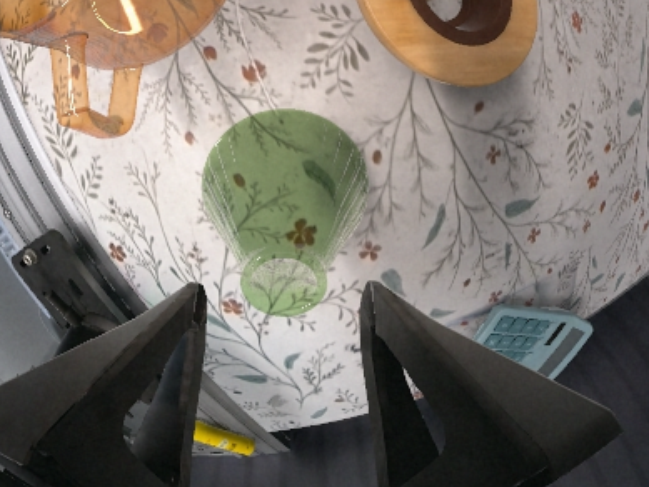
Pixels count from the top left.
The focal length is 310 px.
How far does the camera sit from the transparent green vessel @ (299, 192)?

0.116 m.

How far does the camera sit from the yellow tube @ (226, 437)?

0.315 m.

How far does the camera sit from pixel (15, 52)?

0.094 m.

How far does the camera sit from pixel (267, 436)?

0.348 m.

